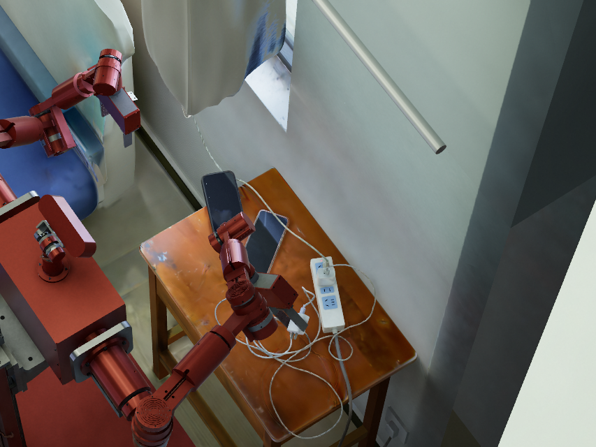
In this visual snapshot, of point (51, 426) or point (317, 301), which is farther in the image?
point (51, 426)

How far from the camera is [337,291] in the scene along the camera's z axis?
4.576 meters

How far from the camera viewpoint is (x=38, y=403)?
4974 millimetres

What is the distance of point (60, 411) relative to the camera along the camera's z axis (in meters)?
4.968

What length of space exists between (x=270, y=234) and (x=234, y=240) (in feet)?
1.384

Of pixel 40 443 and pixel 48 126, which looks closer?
pixel 48 126

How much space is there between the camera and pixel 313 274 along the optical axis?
459.8cm

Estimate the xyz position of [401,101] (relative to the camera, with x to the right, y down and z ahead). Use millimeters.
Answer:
(185, -218, 3465)

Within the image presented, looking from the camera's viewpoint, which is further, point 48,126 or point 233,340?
point 48,126

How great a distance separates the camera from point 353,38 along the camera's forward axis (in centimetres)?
351.8

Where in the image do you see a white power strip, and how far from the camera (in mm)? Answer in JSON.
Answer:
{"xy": [327, 297], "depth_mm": 4568}

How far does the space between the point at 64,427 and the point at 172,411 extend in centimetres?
104.9

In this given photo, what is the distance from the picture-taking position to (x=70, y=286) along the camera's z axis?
4.051 m

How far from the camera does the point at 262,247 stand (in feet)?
15.226

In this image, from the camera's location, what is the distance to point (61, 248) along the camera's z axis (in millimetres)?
3950

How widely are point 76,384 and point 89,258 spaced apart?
99.1 cm

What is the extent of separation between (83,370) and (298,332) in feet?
2.001

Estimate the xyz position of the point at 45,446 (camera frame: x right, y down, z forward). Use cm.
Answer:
(-63.9, 56.6, 492.2)
